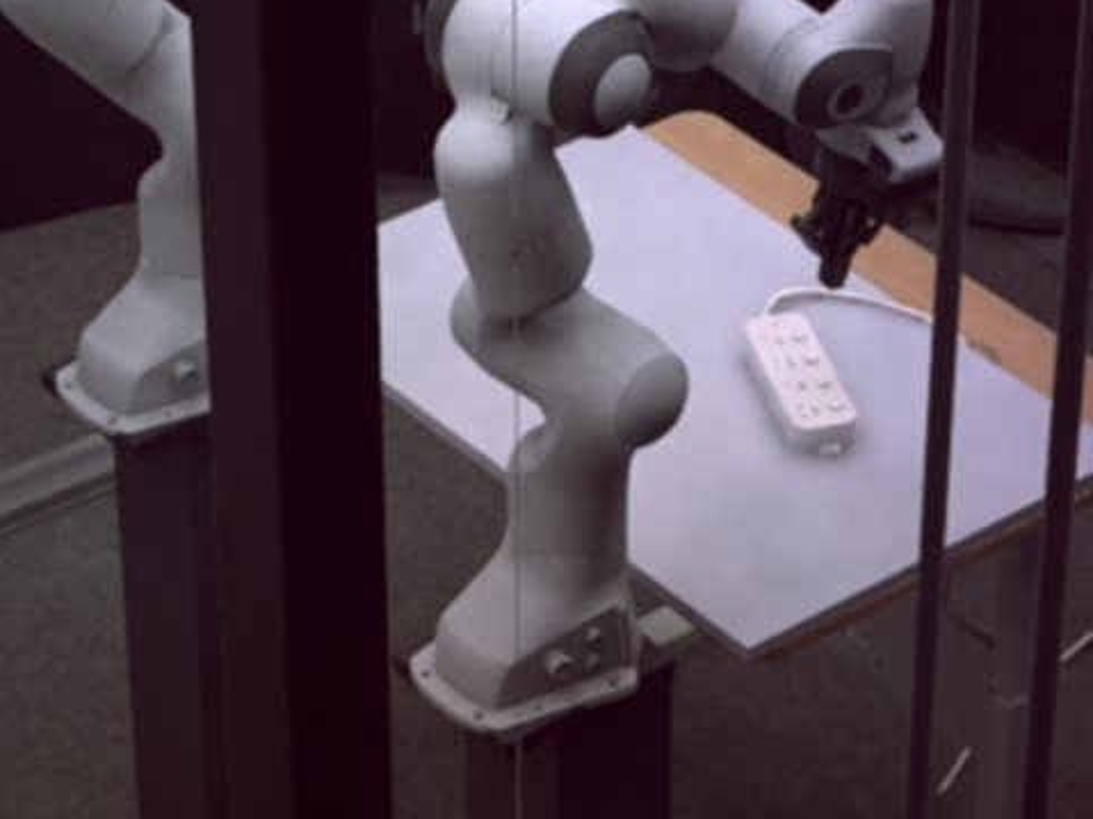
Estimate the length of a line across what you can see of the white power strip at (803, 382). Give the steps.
True size ≈ 7.3 cm
Opposite edges: (769, 400), (832, 368)
Size in pixels = √((832 − 769)² + (400 − 368)²) = 71 px
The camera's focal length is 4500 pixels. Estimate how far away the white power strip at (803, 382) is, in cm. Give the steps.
Depth = focal length × true size / size in pixels = 4500 × 7.3 / 71 = 462.7 cm
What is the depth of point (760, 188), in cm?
493.7
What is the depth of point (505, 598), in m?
4.133
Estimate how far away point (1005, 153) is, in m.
6.267
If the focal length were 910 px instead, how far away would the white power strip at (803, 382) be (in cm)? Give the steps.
Depth = focal length × true size / size in pixels = 910 × 7.3 / 71 = 93.6 cm
